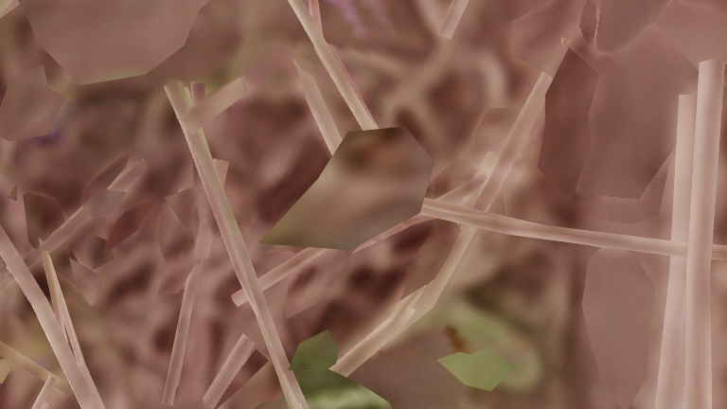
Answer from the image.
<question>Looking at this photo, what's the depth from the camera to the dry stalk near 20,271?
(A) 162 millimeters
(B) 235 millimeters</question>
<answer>(A) 162 millimeters</answer>
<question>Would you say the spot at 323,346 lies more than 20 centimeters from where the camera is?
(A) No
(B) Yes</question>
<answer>(A) No</answer>
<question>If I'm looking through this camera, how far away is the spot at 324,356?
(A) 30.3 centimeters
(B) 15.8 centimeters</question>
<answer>(B) 15.8 centimeters</answer>
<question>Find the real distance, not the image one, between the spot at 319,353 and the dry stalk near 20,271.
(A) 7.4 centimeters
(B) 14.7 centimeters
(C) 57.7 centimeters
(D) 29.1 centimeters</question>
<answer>(A) 7.4 centimeters</answer>
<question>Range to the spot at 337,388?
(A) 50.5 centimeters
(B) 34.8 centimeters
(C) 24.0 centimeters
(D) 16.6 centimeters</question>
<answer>(D) 16.6 centimeters</answer>
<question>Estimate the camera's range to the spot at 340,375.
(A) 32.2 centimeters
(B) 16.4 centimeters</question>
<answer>(B) 16.4 centimeters</answer>
